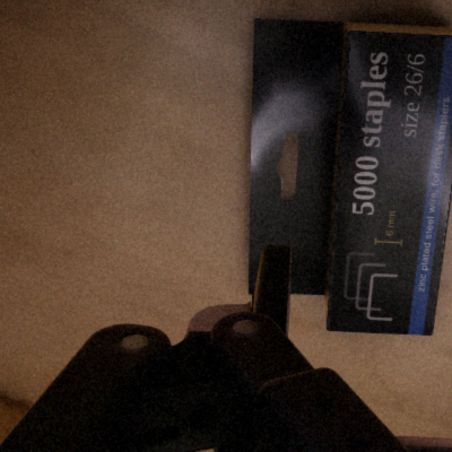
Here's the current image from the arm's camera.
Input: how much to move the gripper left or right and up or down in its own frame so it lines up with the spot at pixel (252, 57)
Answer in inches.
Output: Left: 1.9 in; up: 1.7 in.
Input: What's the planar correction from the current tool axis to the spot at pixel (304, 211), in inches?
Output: Left: 1.2 in; down: 0.7 in.
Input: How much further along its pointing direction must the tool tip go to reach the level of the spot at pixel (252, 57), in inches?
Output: 3.7 in.
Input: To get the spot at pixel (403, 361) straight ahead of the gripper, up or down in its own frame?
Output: Down.
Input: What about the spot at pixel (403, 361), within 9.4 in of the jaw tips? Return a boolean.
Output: True
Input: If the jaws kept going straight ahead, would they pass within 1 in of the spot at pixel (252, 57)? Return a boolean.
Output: False
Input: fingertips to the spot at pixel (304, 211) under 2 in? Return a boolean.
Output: False
